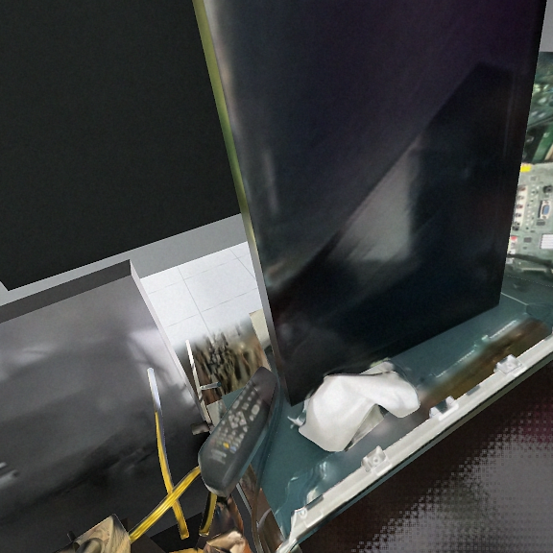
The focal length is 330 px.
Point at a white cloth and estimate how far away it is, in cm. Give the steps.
Pixel: (331, 424)
Endpoints: (301, 434), (401, 375)
Size in pixels = √((401 − 301)² + (434 − 375)²) = 116 px
Physical size ≈ 15.4 cm
Depth = focal length × physical size / size in pixels = 330 × 15.4 / 116 = 43.8 cm
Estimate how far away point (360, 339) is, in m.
0.48
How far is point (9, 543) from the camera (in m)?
0.63
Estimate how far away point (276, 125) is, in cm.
32.6
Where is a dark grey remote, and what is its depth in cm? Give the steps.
Pixel: (224, 442)
Endpoints: (205, 485), (277, 378)
Size in pixels = √((277 − 205)² + (485 − 378)²) = 129 px
Physical size ≈ 16.9 cm
Depth = focal length × physical size / size in pixels = 330 × 16.9 / 129 = 43.2 cm
